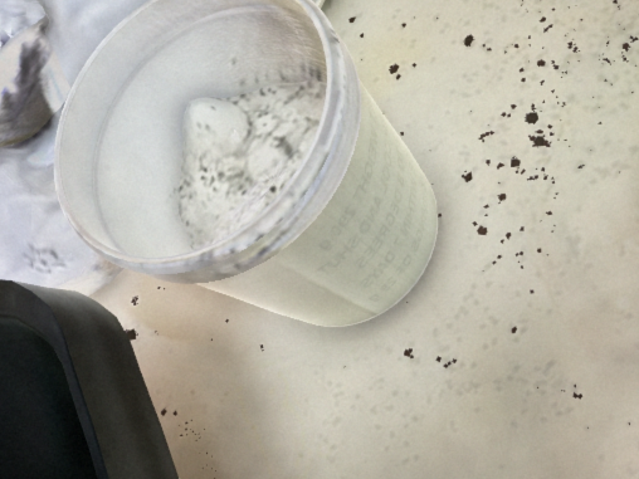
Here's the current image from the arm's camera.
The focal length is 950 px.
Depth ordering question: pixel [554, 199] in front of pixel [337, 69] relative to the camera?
no
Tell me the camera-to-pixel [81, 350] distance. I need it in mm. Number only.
196
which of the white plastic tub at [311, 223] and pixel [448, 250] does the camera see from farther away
pixel [448, 250]
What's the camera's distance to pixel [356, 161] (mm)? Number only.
267
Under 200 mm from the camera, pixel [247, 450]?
no
